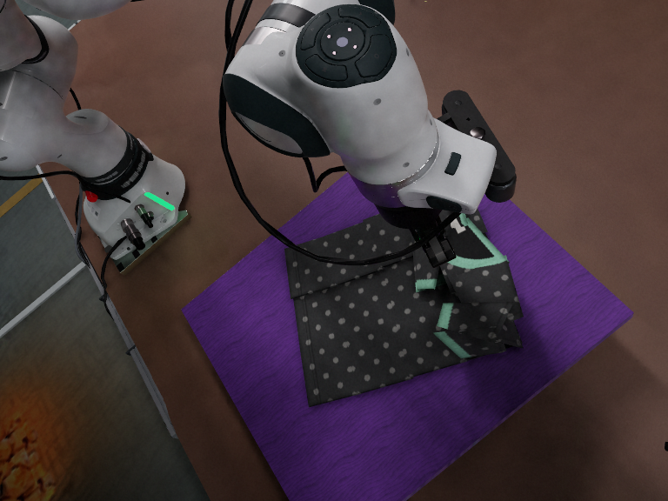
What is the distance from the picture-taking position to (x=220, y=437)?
3.184ft

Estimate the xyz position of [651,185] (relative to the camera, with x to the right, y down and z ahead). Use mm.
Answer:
(471, -96, 893)

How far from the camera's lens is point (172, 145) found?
126.6 centimetres

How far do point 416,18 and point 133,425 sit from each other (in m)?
1.476

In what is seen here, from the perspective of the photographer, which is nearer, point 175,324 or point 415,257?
point 415,257

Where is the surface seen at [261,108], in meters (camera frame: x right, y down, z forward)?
(-0.058, -0.113, 0.479)

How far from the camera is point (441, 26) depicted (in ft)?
3.756

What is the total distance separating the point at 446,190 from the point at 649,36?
70.3 cm

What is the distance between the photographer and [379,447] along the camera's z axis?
0.778 meters

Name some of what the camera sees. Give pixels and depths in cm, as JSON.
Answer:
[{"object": "board", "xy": [561, 309], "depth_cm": 76.8}]

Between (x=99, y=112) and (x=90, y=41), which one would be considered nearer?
(x=99, y=112)

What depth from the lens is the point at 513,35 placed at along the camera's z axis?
1.080 meters

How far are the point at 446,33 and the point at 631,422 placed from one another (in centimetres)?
74.6

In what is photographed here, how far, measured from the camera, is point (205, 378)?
1021mm

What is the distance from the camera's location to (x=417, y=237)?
65.9 centimetres

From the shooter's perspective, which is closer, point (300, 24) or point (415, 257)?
point (300, 24)

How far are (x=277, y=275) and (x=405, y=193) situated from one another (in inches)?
17.56

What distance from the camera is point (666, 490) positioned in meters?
0.740
